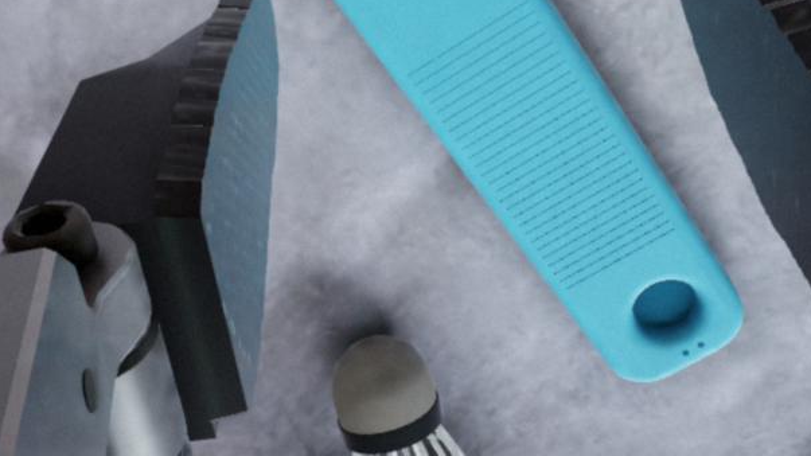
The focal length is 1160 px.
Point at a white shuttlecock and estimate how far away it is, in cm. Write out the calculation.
Pixel: (385, 400)
Edge pixels: (339, 427), (434, 388)
Span in pixels = √((434 - 339)² + (427 - 388)²) = 103 px
Real span ≈ 2.4 cm
Depth = focal length · real span / span in pixels = 1160 · 2.4 / 103 = 27.0 cm
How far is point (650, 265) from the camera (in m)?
0.26
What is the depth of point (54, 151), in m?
0.09
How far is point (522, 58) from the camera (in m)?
0.23
